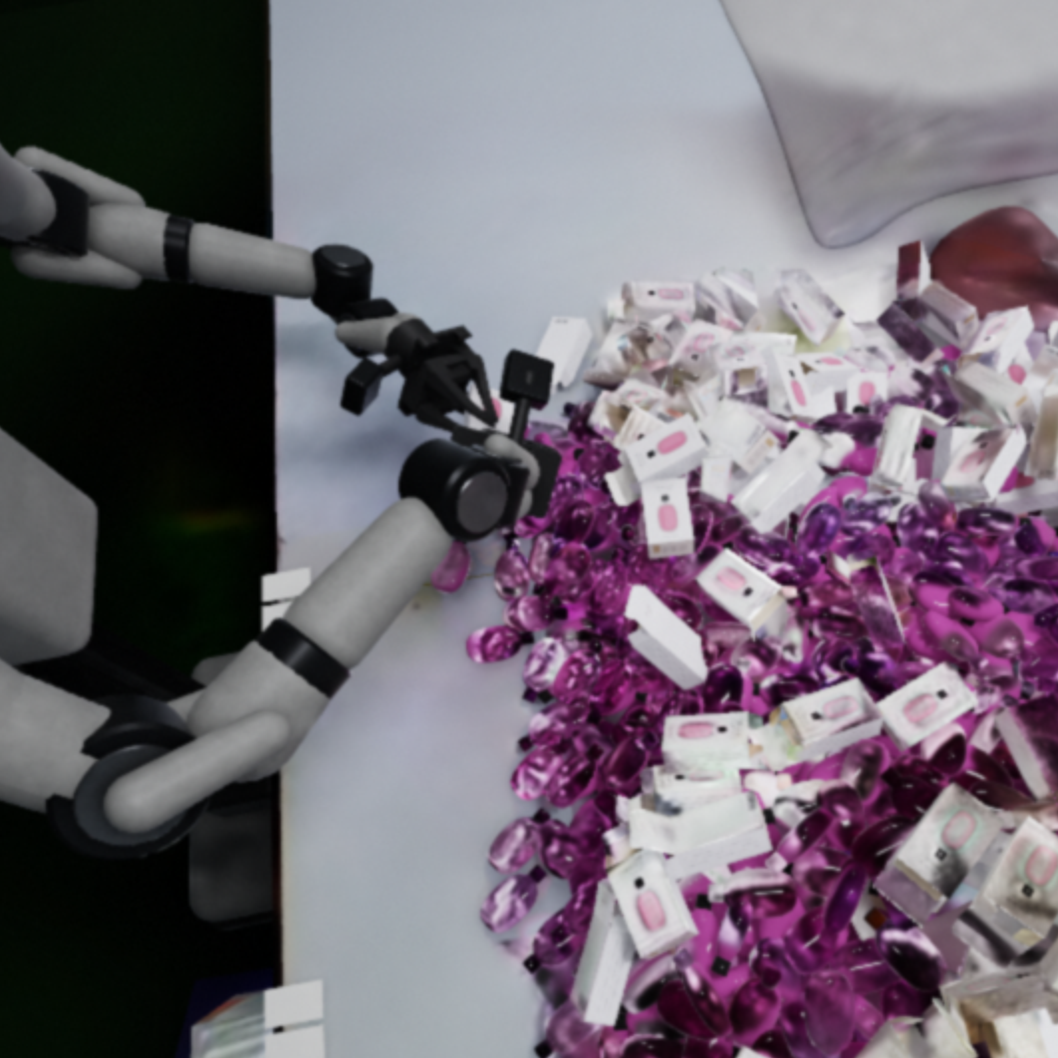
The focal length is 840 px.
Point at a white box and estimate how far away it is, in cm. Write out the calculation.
Location: (676, 793)
Endpoints: (617, 803), (738, 769)
Apparent size = √((738 − 617)² + (803 − 769)²) = 126 px
Physical size ≈ 11.9 cm
Distance from the camera = focal length × physical size / apparent size = 840 × 11.9 / 126 = 79.3 cm
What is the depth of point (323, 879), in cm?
84.7
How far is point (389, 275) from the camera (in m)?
1.15
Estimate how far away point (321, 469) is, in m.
1.03
